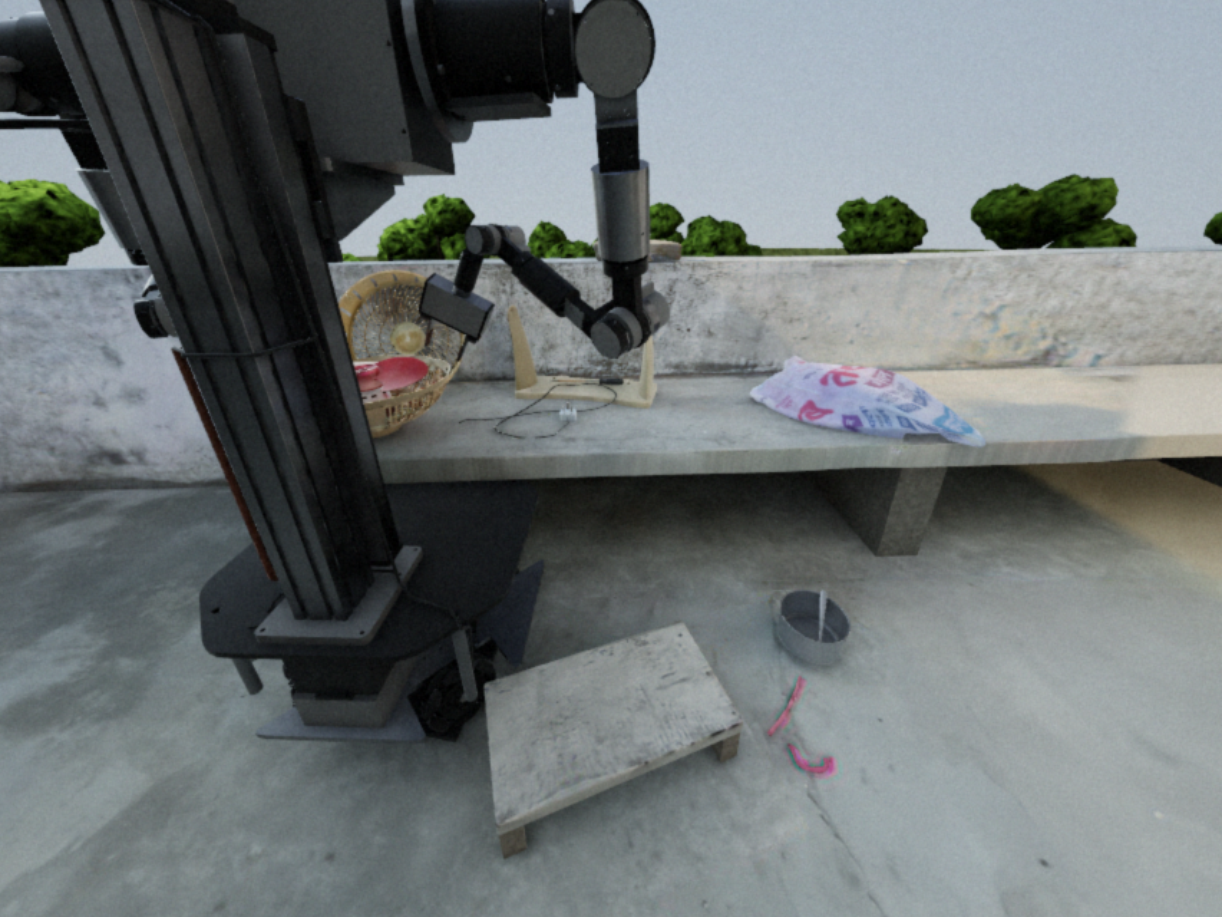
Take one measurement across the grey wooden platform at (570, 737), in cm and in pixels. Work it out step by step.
Actual span ≈ 40.4 cm
Edges: (490, 773), (714, 673)
Apparent span = √((714 - 490)² + (773 - 673)²) = 245 px
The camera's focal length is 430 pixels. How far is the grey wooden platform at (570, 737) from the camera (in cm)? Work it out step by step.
Distance from the camera = focal length · actual span / apparent span = 430 · 40.4 / 245 = 70.9 cm
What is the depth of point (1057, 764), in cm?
73.3
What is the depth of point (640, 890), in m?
0.60
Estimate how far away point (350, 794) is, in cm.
70.7
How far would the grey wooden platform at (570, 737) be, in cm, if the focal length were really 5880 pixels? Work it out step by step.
Distance from the camera = focal length · actual span / apparent span = 5880 · 40.4 / 245 = 969.6 cm
